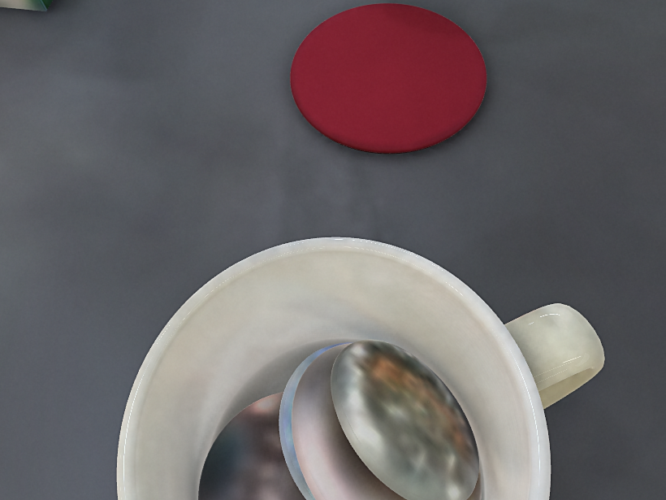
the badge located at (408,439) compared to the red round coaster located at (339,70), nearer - The badge.
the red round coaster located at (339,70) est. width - 0.087 meters.
